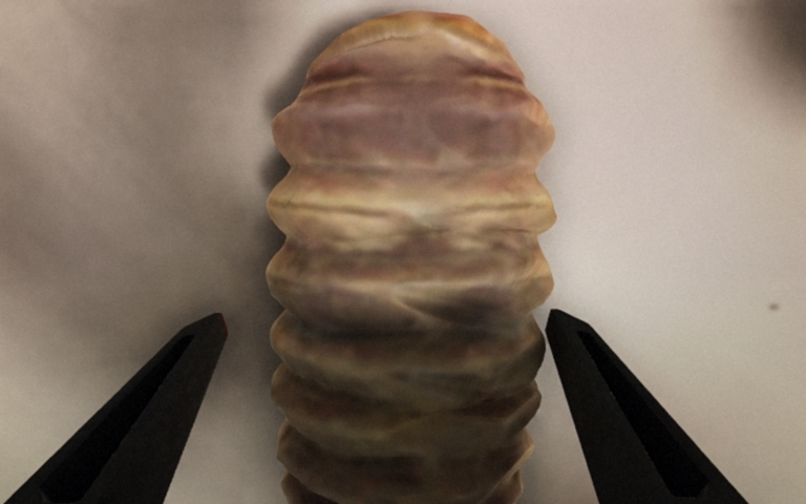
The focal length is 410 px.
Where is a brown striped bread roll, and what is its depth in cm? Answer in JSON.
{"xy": [368, 230], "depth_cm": 8.8}
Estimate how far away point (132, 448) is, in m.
0.074
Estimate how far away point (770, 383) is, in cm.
13.7
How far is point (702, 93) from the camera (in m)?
0.122
